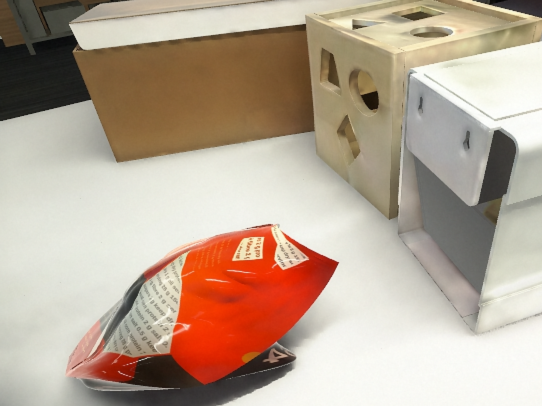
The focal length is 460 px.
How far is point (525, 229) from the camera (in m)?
0.25
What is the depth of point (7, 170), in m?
0.52
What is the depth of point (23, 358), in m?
0.31
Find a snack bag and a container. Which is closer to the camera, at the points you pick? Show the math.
Snack bag: pixel (201, 304), depth ≈ 23.8 cm
Container: pixel (517, 148), depth ≈ 21.2 cm
Depths: 21.2 < 23.8
Closer: container
